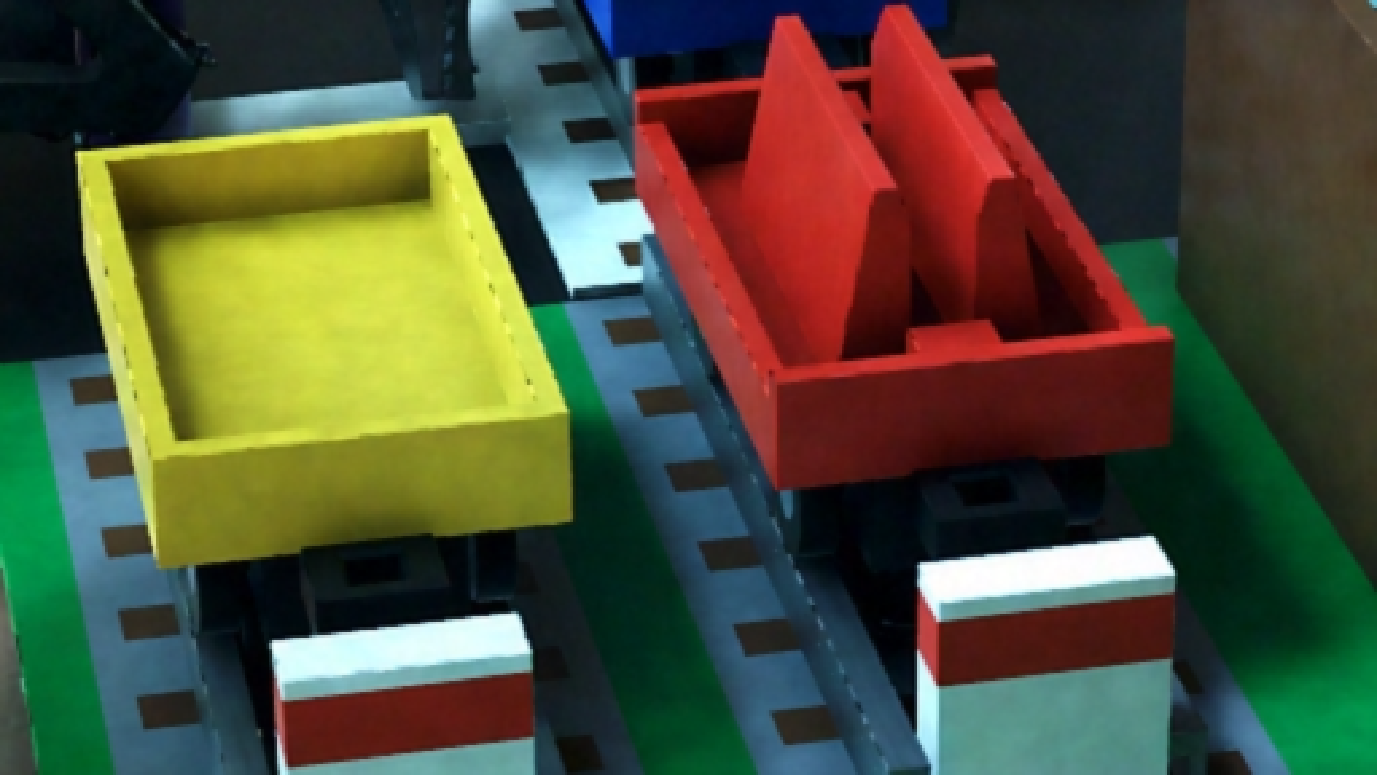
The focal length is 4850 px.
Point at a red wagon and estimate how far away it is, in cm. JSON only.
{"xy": [910, 364], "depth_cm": 65.5}
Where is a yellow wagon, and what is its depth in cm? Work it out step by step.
Location: (356, 305)
Opposite edges: (129, 440), (541, 344)
Apparent size = sqrt((541 - 129)^2 + (440 - 344)^2) = 423 px
Real size: about 5.8 cm
Depth = focal length * real size / apparent size = 4850 * 5.8 / 423 = 66.5 cm
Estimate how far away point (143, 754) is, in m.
0.663
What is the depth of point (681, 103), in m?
0.733
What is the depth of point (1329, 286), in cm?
70.2
